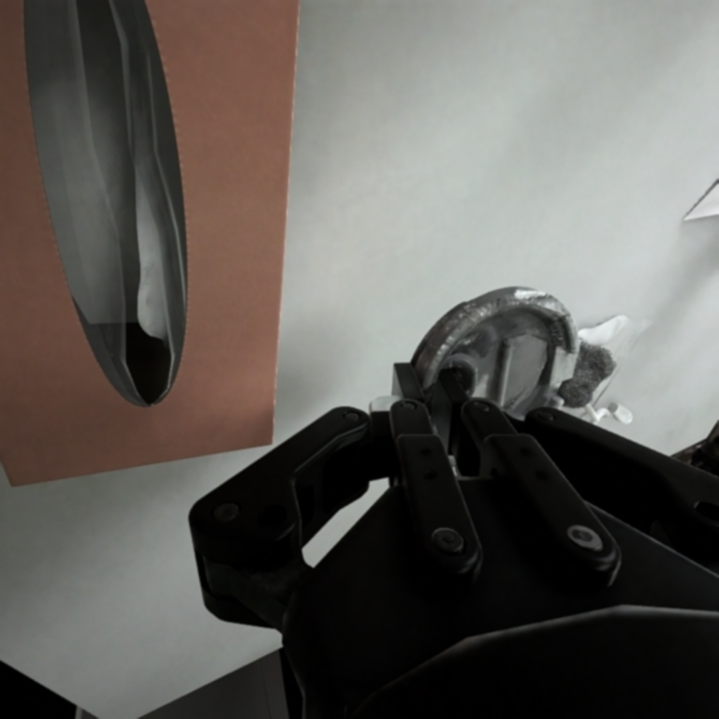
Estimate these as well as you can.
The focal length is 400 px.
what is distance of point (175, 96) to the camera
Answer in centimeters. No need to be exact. 12 cm
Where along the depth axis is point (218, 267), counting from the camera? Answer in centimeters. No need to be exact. 16 cm
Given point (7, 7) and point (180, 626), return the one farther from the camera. Point (180, 626)
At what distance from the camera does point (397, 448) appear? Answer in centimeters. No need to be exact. 11 cm
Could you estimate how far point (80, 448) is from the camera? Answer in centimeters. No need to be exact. 18 cm
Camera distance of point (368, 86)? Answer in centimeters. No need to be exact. 26 cm
